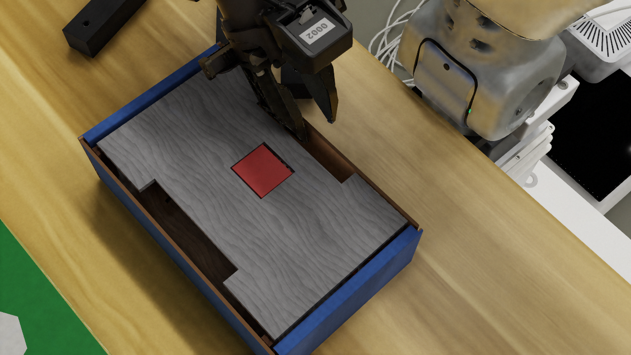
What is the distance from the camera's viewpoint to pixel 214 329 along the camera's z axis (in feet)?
1.634

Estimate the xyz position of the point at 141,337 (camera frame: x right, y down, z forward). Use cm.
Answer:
(-12.2, 11.2, 49.5)

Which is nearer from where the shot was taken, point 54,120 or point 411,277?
point 411,277

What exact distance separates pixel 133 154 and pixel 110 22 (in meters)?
0.167

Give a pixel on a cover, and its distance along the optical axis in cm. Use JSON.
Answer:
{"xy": [192, 140], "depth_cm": 50.2}

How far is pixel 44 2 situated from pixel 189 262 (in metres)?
0.321

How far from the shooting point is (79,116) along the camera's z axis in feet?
1.903

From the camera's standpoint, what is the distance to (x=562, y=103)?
67.8cm

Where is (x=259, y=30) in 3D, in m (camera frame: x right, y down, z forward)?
(-0.035, -0.092, 0.442)

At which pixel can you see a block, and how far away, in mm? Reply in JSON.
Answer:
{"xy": [93, 29], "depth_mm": 594}

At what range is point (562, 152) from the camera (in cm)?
119.3

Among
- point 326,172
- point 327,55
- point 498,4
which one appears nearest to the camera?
point 327,55

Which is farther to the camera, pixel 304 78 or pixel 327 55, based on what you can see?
pixel 304 78

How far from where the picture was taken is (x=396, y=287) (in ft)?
1.688

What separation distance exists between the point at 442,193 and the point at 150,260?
0.748 feet

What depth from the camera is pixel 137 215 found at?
0.509 metres

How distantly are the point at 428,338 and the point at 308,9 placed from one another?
24.1cm

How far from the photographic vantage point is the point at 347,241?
1.532 ft

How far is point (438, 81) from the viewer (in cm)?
56.9
